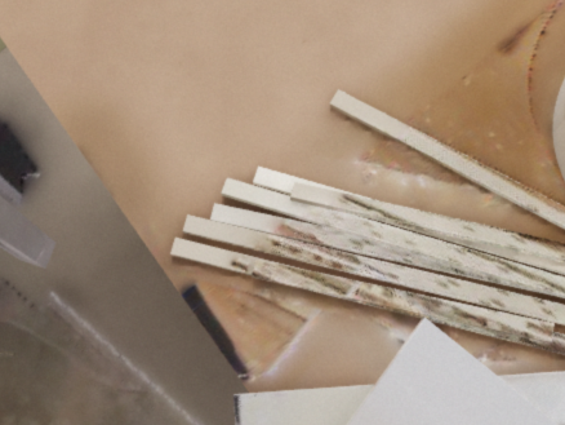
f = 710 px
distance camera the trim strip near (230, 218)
Approximately 57.8cm.
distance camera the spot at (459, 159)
Approximately 57.4cm.
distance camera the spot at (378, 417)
Approximately 46.8cm.
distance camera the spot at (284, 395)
Approximately 52.9cm.
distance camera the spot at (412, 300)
Approximately 54.8cm.
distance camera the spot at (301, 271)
Approximately 55.8cm.
